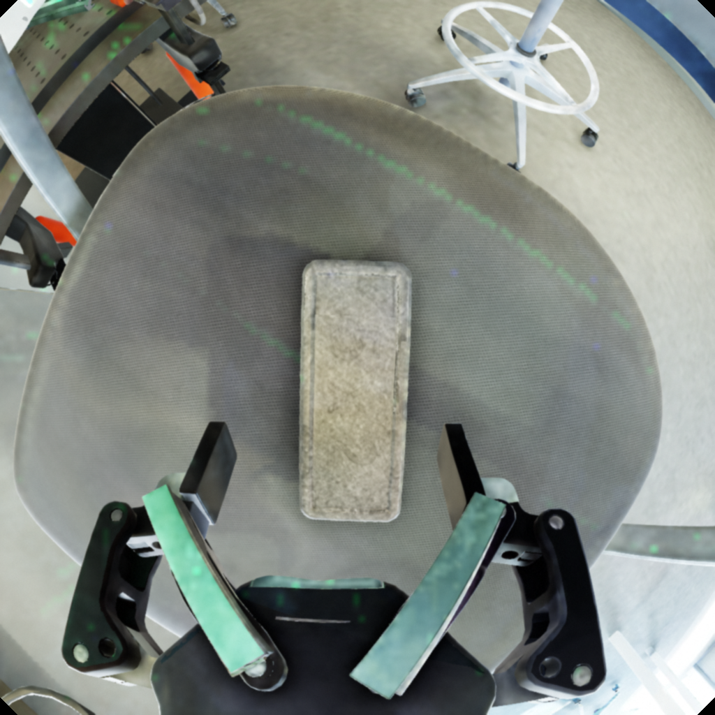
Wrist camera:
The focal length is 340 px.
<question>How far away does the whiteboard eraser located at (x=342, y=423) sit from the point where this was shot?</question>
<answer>Roughly 157 mm</answer>
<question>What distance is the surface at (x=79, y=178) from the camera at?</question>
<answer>Roughly 714 mm</answer>
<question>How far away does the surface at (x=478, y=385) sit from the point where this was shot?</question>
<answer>Roughly 183 mm</answer>
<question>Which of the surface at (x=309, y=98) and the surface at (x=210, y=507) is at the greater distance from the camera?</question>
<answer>The surface at (x=309, y=98)</answer>
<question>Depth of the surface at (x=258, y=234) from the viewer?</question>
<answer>Roughly 181 mm</answer>
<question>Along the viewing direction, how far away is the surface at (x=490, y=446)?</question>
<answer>Roughly 182 mm</answer>
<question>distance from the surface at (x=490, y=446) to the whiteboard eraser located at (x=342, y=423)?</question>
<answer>Roughly 90 mm</answer>
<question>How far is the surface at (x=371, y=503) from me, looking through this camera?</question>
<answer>Roughly 158 mm</answer>
